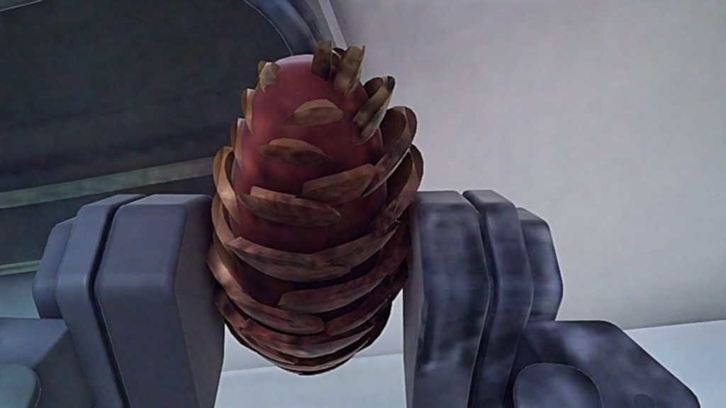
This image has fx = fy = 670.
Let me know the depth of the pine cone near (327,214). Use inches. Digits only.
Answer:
3.6
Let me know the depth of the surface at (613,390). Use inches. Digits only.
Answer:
3.3
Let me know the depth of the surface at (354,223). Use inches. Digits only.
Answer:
3.8
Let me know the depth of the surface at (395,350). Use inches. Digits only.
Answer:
13.6
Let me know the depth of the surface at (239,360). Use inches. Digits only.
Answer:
14.4
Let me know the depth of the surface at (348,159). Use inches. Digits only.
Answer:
3.6
